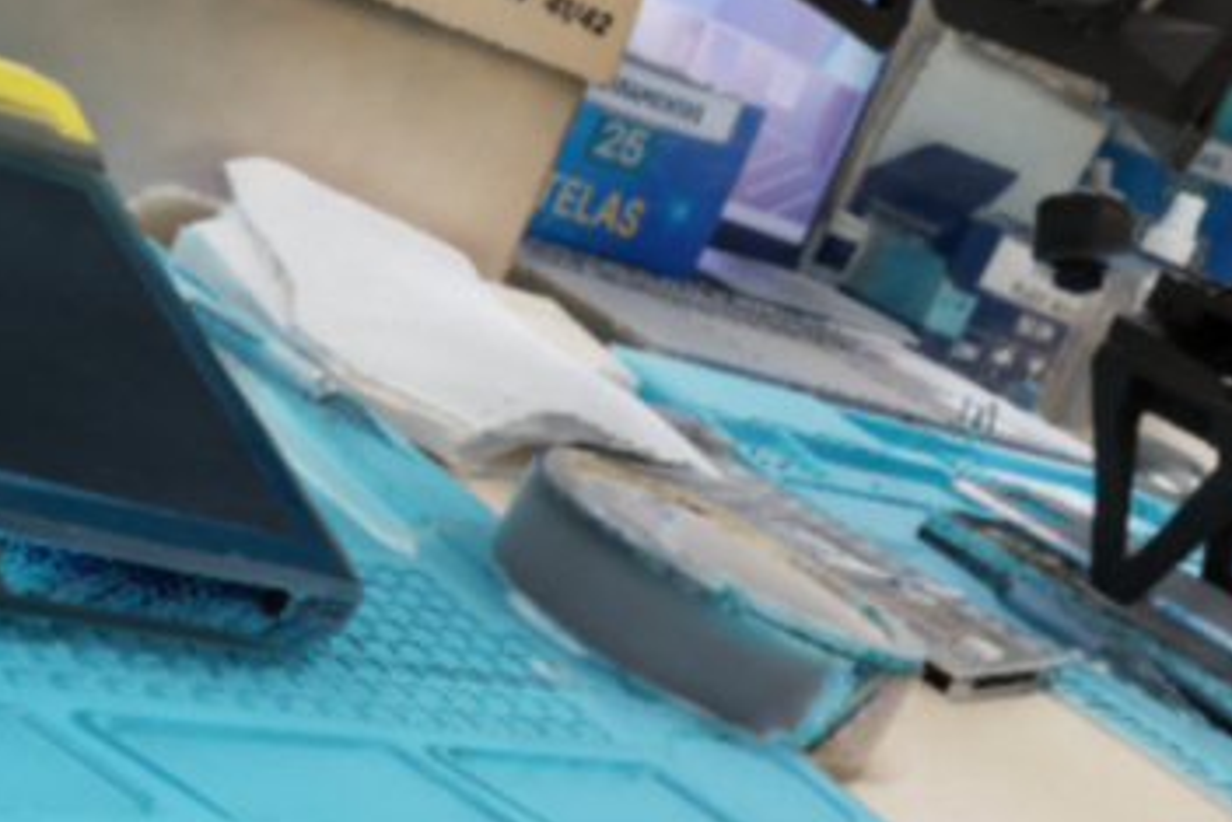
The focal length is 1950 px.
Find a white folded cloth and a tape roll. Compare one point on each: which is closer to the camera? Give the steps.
White folded cloth: at (264, 257), depth: about 56.3 cm
Tape roll: at (761, 701), depth: about 37.7 cm
Depths: 37.7 < 56.3
Closer: tape roll
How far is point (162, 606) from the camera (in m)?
0.30
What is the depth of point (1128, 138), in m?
1.25
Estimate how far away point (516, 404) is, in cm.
50.3
